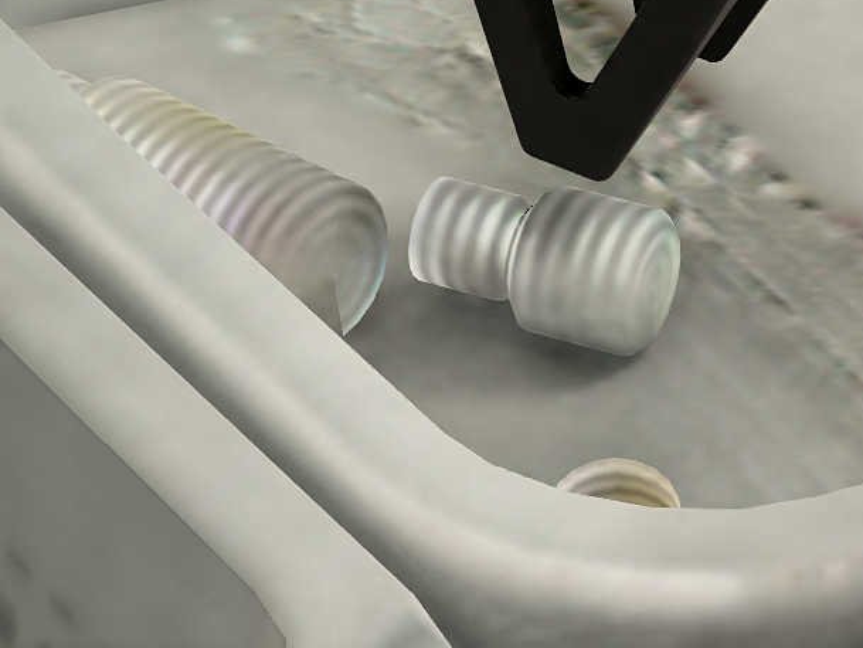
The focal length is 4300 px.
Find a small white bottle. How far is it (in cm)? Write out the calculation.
Position in the image: (580, 250)
Edge pixels: (412, 224), (674, 291)
Size in the image = √((674 − 412)² + (291 − 224)²) = 270 px
Actual size ≈ 4.3 cm
Distance from the camera = focal length × actual size ÷ size in the image = 4300 × 4.3 ÷ 270 = 68.5 cm
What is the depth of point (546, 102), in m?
0.641
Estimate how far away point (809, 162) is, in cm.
73.7
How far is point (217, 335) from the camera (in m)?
0.485
